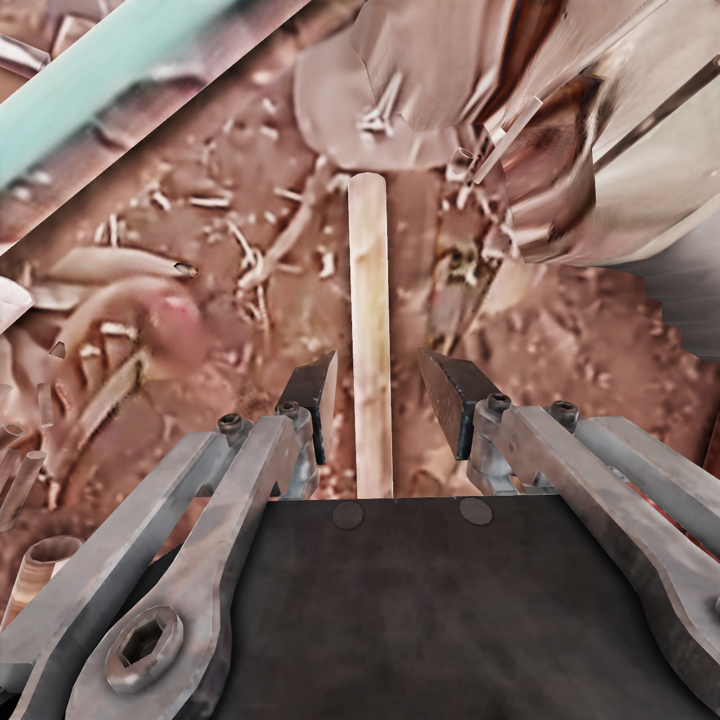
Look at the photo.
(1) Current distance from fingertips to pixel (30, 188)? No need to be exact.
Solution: 7 inches
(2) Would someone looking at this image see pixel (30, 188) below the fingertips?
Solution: no
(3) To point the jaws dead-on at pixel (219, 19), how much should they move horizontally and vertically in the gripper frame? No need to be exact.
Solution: left 3 inches / up 5 inches
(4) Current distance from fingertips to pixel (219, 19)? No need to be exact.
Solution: 6 inches
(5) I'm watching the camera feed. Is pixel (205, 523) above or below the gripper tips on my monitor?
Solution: below
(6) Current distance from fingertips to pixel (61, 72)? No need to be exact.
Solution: 7 inches
